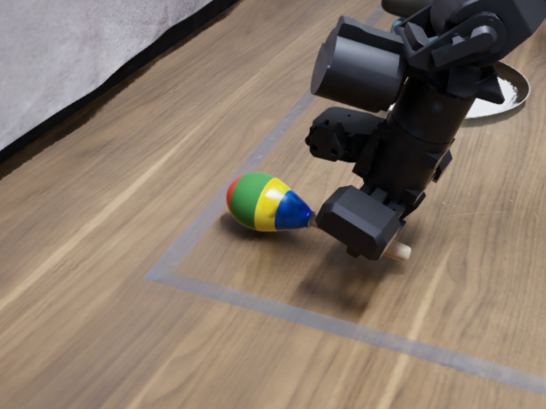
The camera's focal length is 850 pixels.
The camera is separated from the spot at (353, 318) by 74.5 centimetres.
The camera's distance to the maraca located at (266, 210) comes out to 81.7 centimetres.
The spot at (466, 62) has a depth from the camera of 64.9 centimetres.
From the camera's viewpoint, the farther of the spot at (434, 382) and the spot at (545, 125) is the spot at (545, 125).
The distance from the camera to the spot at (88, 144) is 101.9 centimetres.
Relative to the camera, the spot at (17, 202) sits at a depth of 89.9 centimetres.
